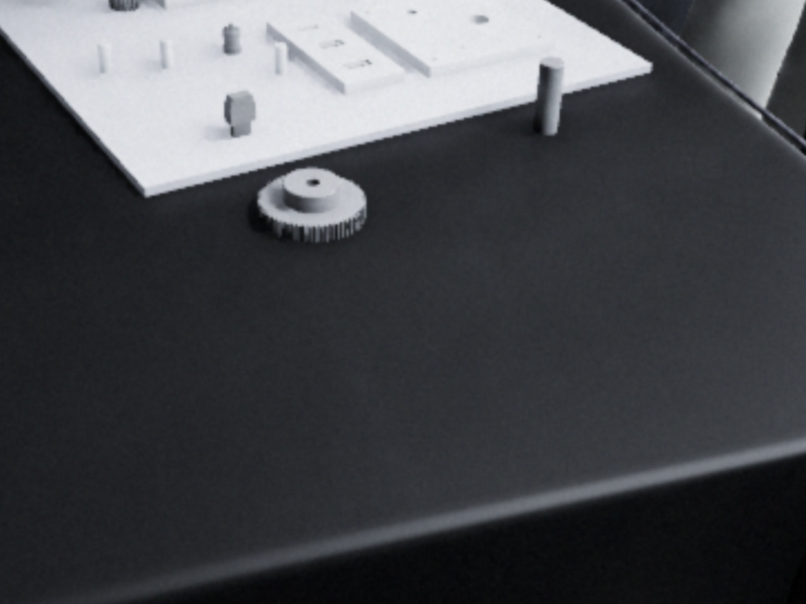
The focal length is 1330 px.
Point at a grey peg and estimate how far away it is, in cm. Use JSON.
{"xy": [547, 69], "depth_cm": 83.8}
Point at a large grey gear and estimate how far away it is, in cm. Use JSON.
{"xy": [309, 196], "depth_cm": 74.1}
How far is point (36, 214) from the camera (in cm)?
74.6
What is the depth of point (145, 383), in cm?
63.2
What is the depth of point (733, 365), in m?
0.68
